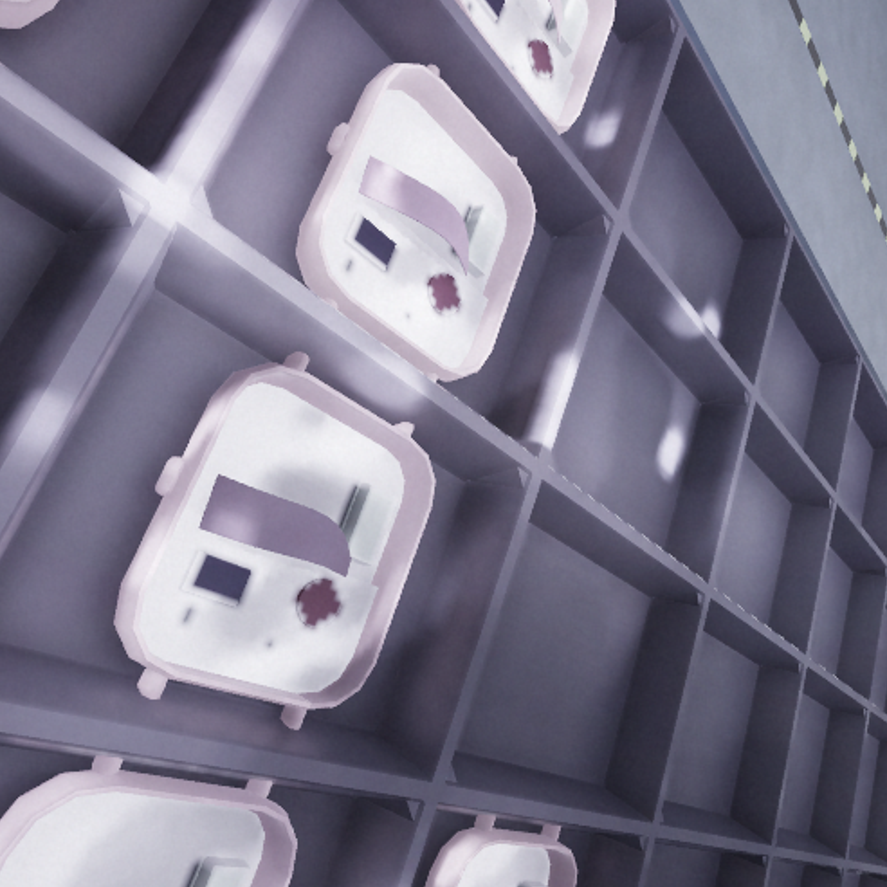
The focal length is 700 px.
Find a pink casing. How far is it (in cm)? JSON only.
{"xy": [320, 509], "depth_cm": 11.1}
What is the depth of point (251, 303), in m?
0.095
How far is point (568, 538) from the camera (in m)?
0.156
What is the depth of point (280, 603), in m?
0.105
